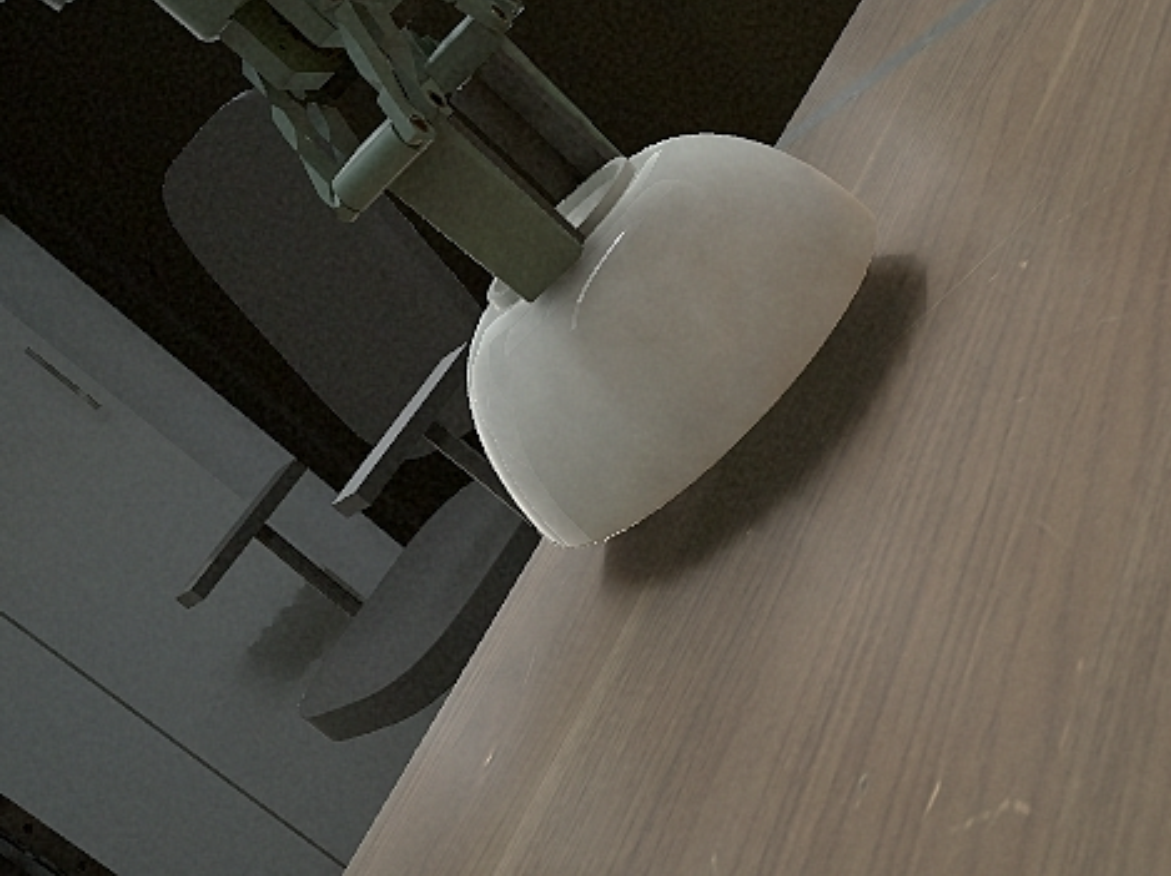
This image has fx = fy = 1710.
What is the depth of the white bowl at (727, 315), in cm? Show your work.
Actual size ≈ 12.7 cm
Opposite edges: (497, 473), (806, 164)
Size in pixels = √((806 - 497)² + (473 - 164)²) = 437 px
Distance from the camera = focal length · actual size / size in pixels = 1710 · 12.7 / 437 = 49.7 cm
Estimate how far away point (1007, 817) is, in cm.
28.9
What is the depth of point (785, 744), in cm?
36.7
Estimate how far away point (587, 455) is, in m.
0.47
